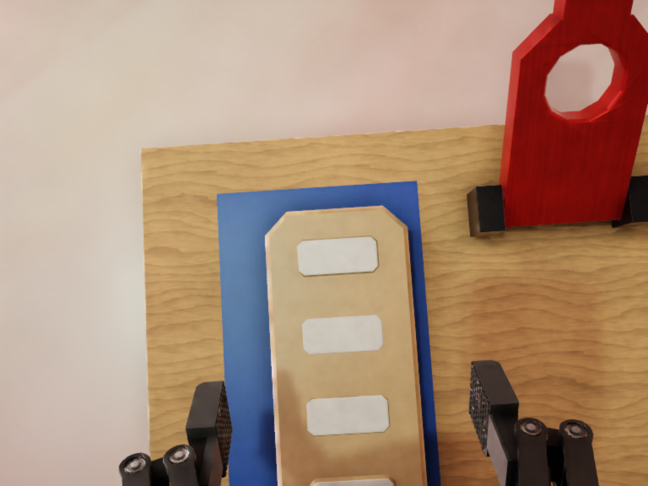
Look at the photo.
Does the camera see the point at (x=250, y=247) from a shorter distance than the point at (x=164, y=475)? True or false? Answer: false
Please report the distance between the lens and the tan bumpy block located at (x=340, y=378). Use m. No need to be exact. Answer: It's roughly 0.23 m from the lens.
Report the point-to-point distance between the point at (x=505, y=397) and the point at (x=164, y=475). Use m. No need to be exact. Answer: About 0.09 m.
